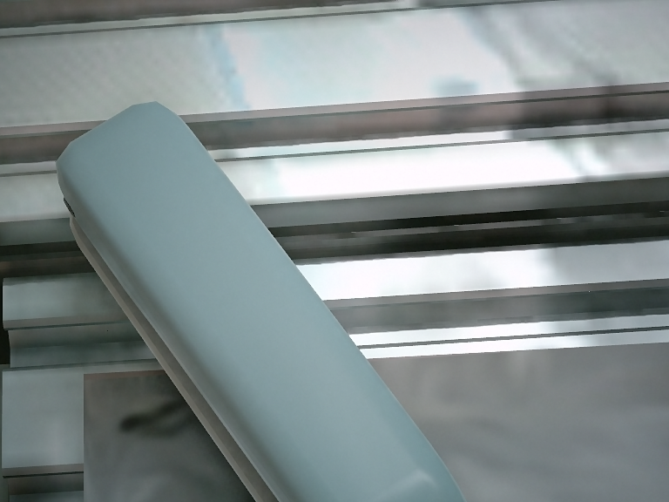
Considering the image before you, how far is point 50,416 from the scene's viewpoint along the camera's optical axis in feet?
1.543

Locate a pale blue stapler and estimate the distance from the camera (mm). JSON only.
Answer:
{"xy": [233, 336], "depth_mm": 413}

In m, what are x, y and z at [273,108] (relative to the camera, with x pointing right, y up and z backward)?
(-0.012, 0.027, -0.476)

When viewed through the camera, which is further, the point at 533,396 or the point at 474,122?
the point at 474,122

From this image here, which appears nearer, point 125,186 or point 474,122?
point 125,186

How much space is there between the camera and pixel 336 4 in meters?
0.495

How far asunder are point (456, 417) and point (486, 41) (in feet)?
0.251

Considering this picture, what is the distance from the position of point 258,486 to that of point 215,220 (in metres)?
0.048

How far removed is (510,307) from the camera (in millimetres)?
484

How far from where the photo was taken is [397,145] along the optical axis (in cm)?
48.1

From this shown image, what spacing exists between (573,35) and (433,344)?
0.065 meters

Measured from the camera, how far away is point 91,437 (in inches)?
17.79

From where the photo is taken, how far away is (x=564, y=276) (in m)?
0.478

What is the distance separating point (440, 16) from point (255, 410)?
10.9 centimetres

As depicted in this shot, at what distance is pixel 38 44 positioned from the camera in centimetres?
48.4

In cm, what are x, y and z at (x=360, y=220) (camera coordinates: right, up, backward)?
(0.5, 0.6, -47.5)

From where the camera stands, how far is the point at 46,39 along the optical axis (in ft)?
1.588

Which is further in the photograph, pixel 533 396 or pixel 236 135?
pixel 236 135
